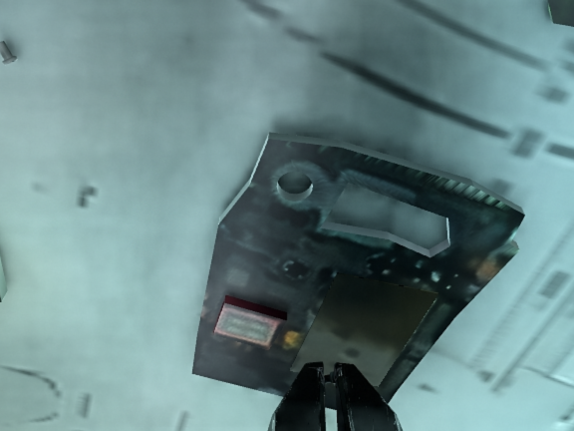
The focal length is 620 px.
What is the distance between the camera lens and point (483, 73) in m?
0.101

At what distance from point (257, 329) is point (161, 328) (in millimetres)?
24

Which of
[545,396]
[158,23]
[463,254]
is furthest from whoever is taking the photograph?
[545,396]

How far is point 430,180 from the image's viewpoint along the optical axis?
4.32 inches

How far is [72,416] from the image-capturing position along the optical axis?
6.29 inches

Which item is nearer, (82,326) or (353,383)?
(353,383)

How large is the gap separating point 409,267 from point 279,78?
0.046 m

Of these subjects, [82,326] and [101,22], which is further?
[82,326]

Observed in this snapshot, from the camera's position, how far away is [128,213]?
0.395 feet

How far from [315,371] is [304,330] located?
0.017 meters

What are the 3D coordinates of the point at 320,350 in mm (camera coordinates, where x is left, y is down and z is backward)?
(-7, 30, -137)

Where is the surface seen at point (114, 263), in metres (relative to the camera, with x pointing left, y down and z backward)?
(0.036, 0.010, -0.128)

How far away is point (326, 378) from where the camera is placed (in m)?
0.122

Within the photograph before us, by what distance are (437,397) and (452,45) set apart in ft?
0.296

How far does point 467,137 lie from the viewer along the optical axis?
0.108 m

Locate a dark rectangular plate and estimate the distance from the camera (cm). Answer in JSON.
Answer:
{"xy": [383, 304], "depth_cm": 12.8}

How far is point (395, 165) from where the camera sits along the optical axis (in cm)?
10.8

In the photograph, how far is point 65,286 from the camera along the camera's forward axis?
0.435 feet
